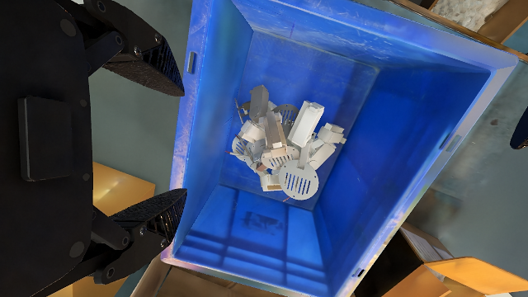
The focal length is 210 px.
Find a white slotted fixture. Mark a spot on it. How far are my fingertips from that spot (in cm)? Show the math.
Where the fingertips would meet: at (187, 142), depth: about 19.8 cm
White slotted fixture: at (301, 138), depth: about 33.8 cm
Forward = object depth - fingertip depth = 33.8 - 19.8 = 14.0 cm
Right of the fingertips: about 13.3 cm
Down from the fingertips: about -1.1 cm
Total distance = sqrt(forward^2 + right^2 + down^2) = sqrt(14.0^2 + 13.3^2 + (-1.1)^2) = 19.3 cm
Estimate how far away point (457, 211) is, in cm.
50.4
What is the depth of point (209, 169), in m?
0.395
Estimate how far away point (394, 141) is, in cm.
30.2
